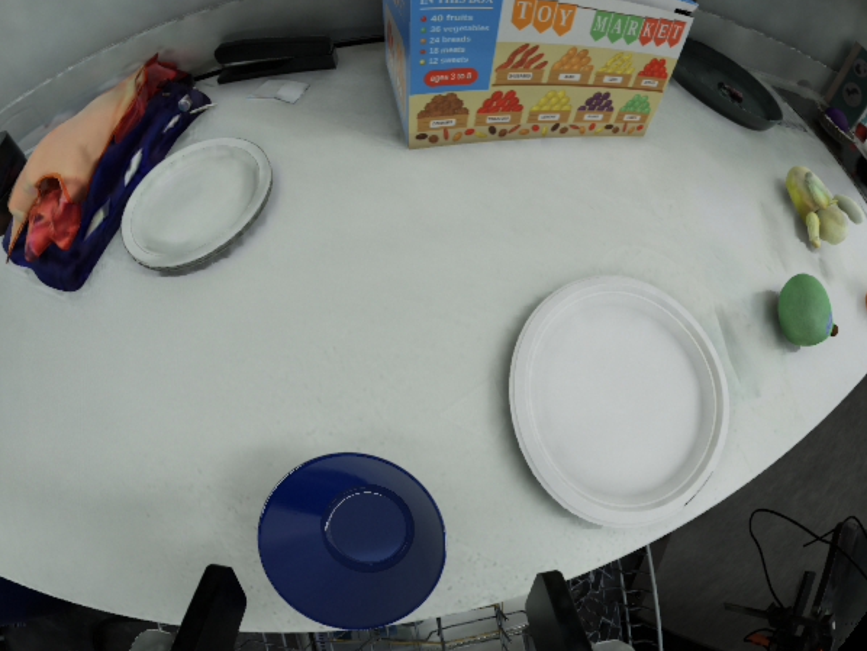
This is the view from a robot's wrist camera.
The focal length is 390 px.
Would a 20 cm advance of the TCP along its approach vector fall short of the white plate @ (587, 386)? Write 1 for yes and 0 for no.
0
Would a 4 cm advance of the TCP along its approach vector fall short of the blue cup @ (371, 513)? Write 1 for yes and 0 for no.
1
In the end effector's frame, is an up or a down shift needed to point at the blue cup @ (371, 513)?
down
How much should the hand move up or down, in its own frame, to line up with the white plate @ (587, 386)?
down by 1.2 cm
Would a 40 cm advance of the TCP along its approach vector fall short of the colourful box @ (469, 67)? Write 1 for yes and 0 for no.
0
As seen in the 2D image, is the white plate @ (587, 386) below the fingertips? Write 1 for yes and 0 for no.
0
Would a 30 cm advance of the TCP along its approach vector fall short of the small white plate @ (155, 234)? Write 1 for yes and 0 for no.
0
